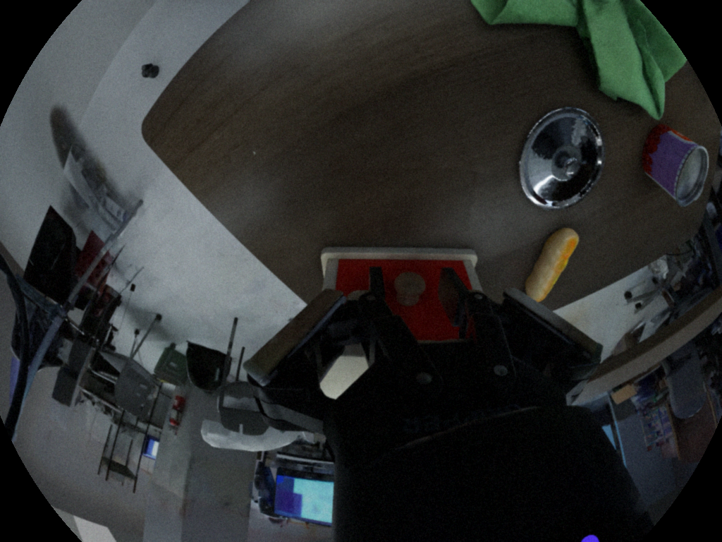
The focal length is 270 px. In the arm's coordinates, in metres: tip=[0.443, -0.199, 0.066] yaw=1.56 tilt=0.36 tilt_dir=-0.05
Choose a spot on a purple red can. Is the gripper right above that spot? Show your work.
Purple red can: at (646, 169)
Where the gripper would land: (401, 218)
Error right in the image ≈ 0.253 m
Error up in the image ≈ 0.095 m
Image right, in the arm's axes = (cos(yaw), sin(yaw)) = (cos(1.56), sin(1.56)) = (0.011, 1.000)
Image up, in the arm's axes = (-sin(yaw), cos(yaw)) = (-1.000, 0.011)
Move = error right × image right + error up × image up = 0.253 × (0.011, 1.000) + 0.095 × (-1.000, 0.011) = (-0.092, 0.254) m
New position = tip + move = (0.443, -0.199) + (-0.092, 0.254) = (0.351, 0.055) m
Distance to move = √((-0.092)² + 0.254²) = 0.270 m
Lined up (within 0.02 m)? 0.270 ≥ 0.02, so no
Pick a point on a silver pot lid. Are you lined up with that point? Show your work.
Silver pot lid: at (570, 142)
Where the gripper would land: (401, 218)
Error right in the image ≈ 0.136 m
Error up in the image ≈ 0.089 m
Image right, in the arm's axes = (cos(yaw), sin(yaw)) = (cos(1.56), sin(1.56)) = (0.011, 1.000)
Image up, in the arm's axes = (-sin(yaw), cos(yaw)) = (-1.000, 0.011)
Move = error right × image right + error up × image up = 0.136 × (0.011, 1.000) + 0.089 × (-1.000, 0.011) = (-0.088, 0.137) m
New position = tip + move = (0.443, -0.199) + (-0.088, 0.137) = (0.355, -0.062) m
Distance to move = √((-0.088)² + 0.137²) = 0.163 m
Lined up (within 0.02 m)? 0.163 ≥ 0.02, so no
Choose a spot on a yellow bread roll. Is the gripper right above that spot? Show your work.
Yellow bread roll: at (553, 256)
Where the gripper would land: (401, 218)
Error right in the image ≈ 0.158 m
Error up in the image ≈ -0.019 m
Image right, in the arm's axes = (cos(yaw), sin(yaw)) = (cos(1.56), sin(1.56)) = (0.011, 1.000)
Image up, in the arm's axes = (-sin(yaw), cos(yaw)) = (-1.000, 0.011)
Move = error right × image right + error up × image up = 0.158 × (0.011, 1.000) + (-0.019) × (-1.000, 0.011) = (0.021, 0.158) m
New position = tip + move = (0.443, -0.199) + (0.021, 0.158) = (0.464, -0.041) m
Distance to move = √(0.021² + 0.158²) = 0.159 m
Lined up (within 0.02 m)? 0.159 ≥ 0.02, so no
